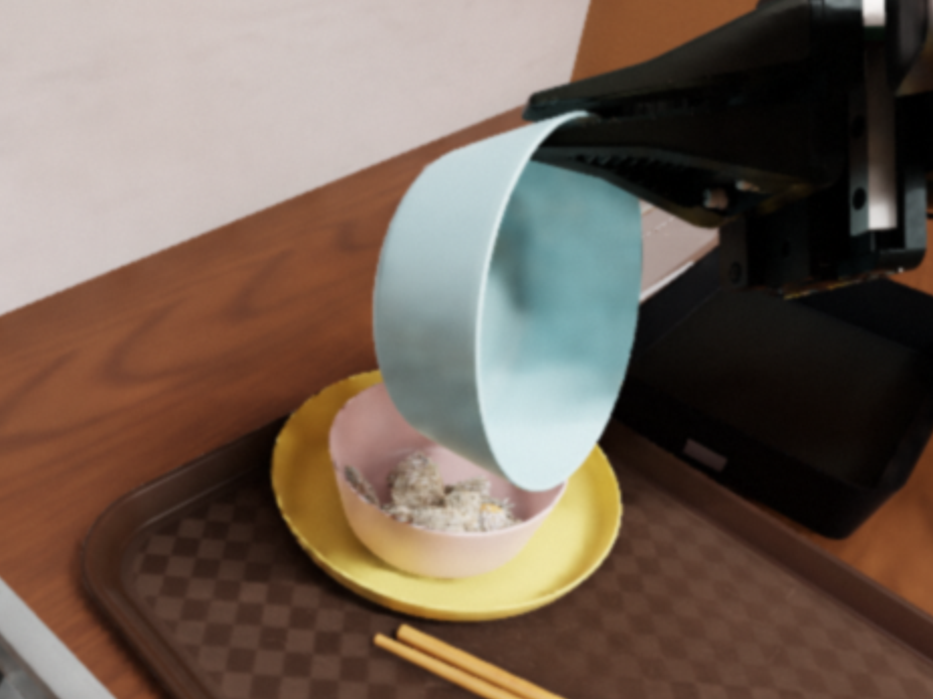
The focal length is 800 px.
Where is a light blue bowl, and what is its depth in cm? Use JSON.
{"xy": [516, 381], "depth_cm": 31.6}
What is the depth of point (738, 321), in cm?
62.1
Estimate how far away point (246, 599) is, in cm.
38.1
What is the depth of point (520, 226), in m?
0.31
